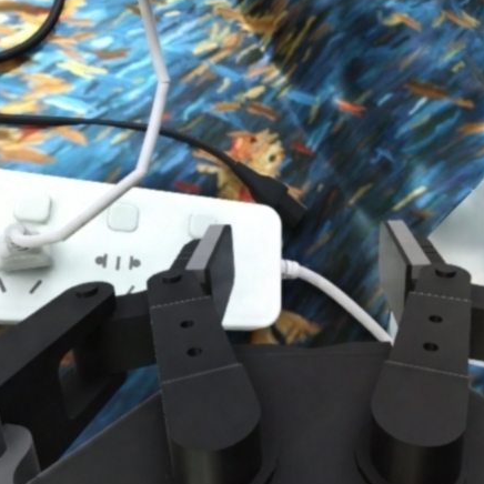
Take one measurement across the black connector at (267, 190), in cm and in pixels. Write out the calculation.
True size ≈ 5.6 cm
Endpoints: (235, 163), (300, 219)
Size in the image = √((300 − 235)² + (219 − 163)²) = 86 px
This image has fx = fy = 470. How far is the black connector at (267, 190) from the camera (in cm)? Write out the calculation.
Distance from the camera = focal length × true size ÷ size in the image = 470 × 5.6 ÷ 86 = 30.6 cm
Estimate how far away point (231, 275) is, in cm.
15.5
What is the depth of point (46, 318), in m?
0.098
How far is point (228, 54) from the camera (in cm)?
34.0
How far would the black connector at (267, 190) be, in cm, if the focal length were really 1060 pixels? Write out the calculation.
Distance from the camera = focal length × true size ÷ size in the image = 1060 × 5.6 ÷ 86 = 69.0 cm
